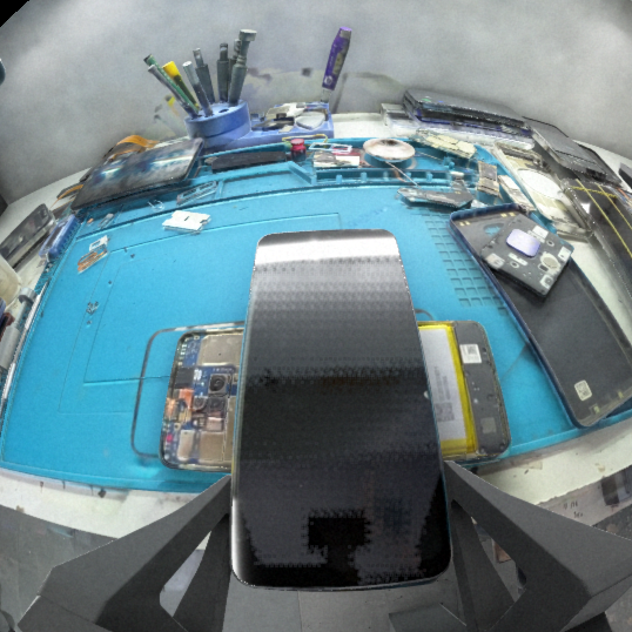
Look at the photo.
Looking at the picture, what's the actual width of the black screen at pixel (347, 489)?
7.5 centimetres or so.

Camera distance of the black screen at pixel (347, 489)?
About 10.1 centimetres.

